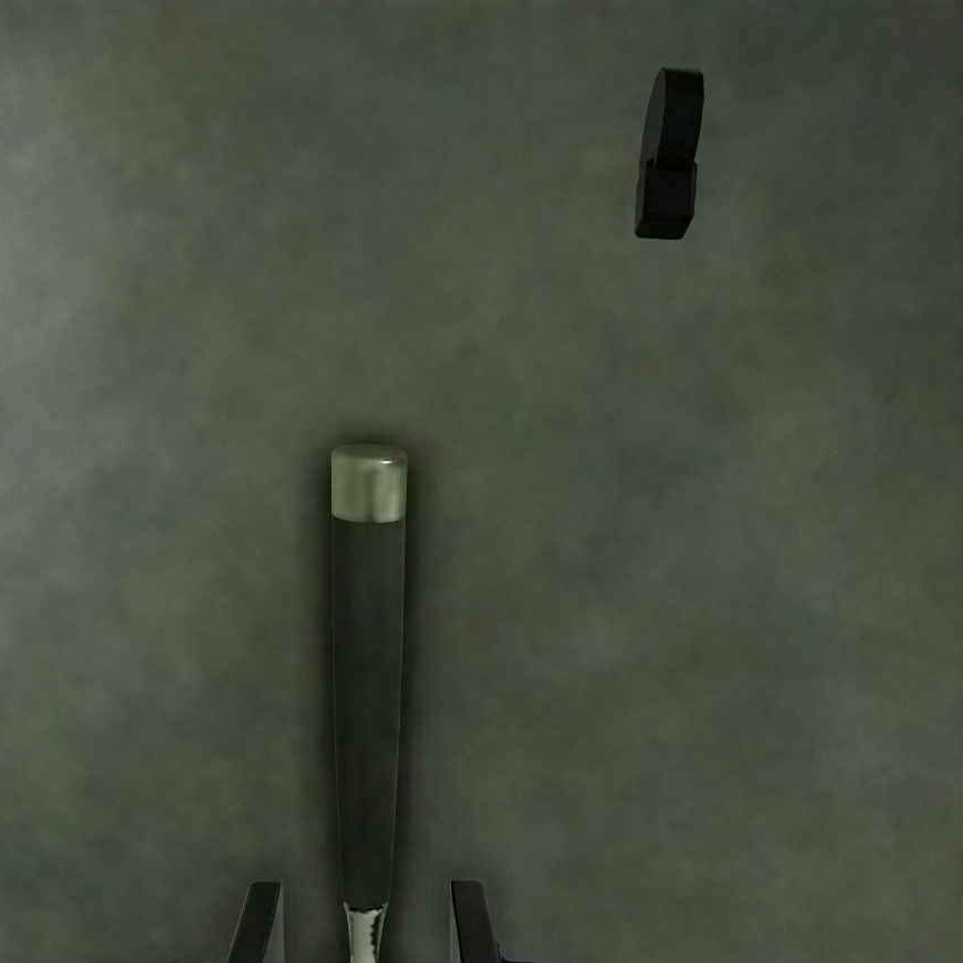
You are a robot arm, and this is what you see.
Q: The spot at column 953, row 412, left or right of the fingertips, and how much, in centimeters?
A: 12.3 centimeters right
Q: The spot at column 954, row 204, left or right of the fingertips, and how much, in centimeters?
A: 12.0 centimeters right
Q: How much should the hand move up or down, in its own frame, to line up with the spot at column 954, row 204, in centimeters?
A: 14.8 centimeters up
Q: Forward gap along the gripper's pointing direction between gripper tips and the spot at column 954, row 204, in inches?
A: approx. 0.6 inches
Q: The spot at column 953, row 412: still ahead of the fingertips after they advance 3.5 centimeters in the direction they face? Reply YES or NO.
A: NO
